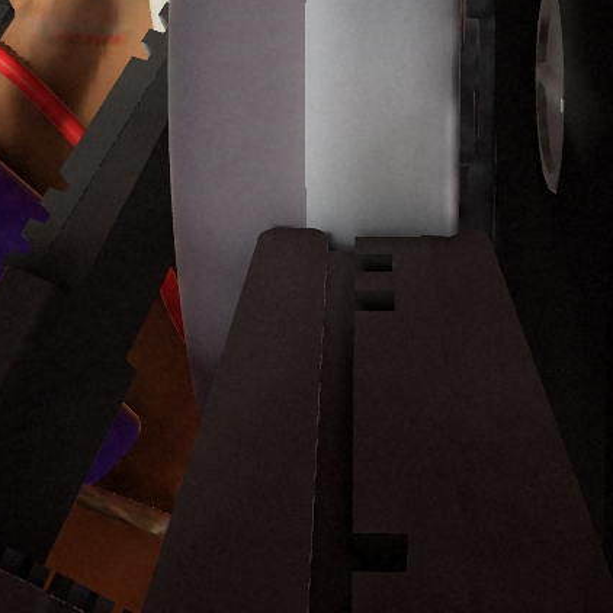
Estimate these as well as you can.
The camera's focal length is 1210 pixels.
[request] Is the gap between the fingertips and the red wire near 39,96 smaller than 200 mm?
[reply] yes
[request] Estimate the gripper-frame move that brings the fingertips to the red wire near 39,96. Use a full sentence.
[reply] Go 56 mm to the left, 35 mm down and 140 mm forward.
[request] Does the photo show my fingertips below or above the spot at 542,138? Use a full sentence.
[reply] The fingertips appear below the spot at 542,138 in the photo.
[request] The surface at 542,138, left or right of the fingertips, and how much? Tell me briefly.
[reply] Something like 17 mm to the right.
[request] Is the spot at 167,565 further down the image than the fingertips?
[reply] Yes.
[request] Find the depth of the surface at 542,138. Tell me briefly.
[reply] The camera is 121 mm from the surface at 542,138.
